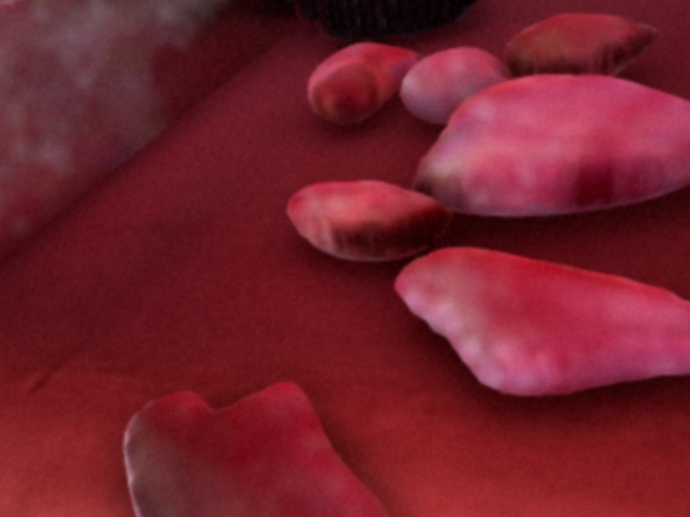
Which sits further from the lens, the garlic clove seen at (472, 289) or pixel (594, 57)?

Pixel (594, 57).

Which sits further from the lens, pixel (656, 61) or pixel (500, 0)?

Pixel (500, 0).

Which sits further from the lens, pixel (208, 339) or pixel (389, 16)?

Pixel (389, 16).

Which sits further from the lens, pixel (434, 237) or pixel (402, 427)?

Pixel (434, 237).

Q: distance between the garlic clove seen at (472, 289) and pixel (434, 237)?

2.4 centimetres.

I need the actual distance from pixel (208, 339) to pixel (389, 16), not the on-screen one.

14.8 centimetres.

